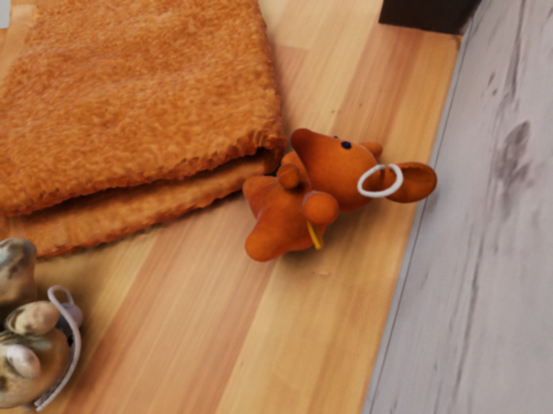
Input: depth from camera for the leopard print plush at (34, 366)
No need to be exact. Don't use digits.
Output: Four inches.
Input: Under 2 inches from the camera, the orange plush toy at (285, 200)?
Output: No.
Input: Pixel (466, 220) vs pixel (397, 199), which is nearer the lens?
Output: Pixel (466, 220).
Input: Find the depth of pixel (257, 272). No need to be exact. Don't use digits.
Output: Five inches.
